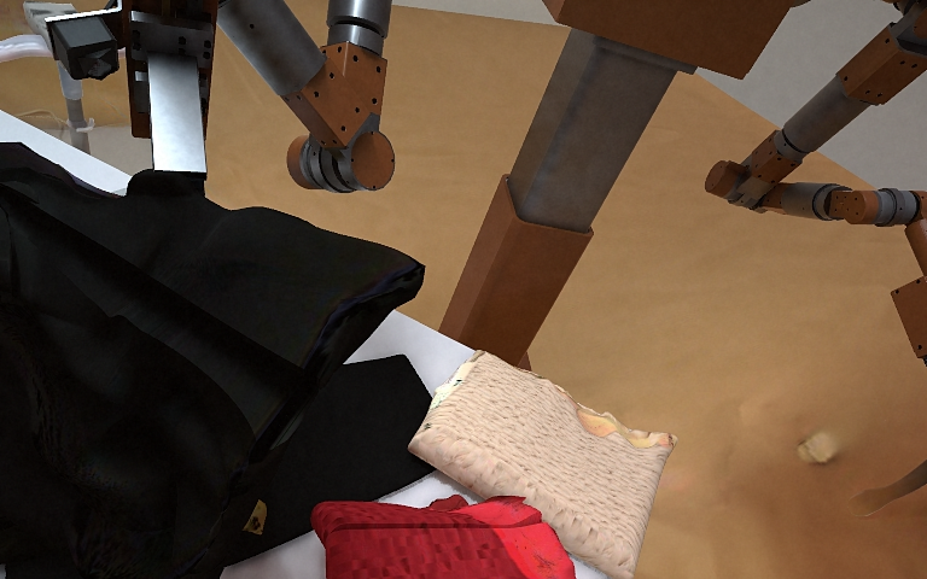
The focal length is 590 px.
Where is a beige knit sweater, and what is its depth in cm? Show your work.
Position in the image: (518, 438)
Endpoints: (428, 411), (651, 510)
Size in the image = sqrt((651 - 428)^2 + (510 - 411)^2) = 244 px
Actual size ≈ 31.7 cm
Distance from the camera = focal length * actual size / size in the image = 590 * 31.7 / 244 = 76.7 cm
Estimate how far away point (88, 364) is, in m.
0.29
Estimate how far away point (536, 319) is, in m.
1.05
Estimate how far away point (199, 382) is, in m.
0.30
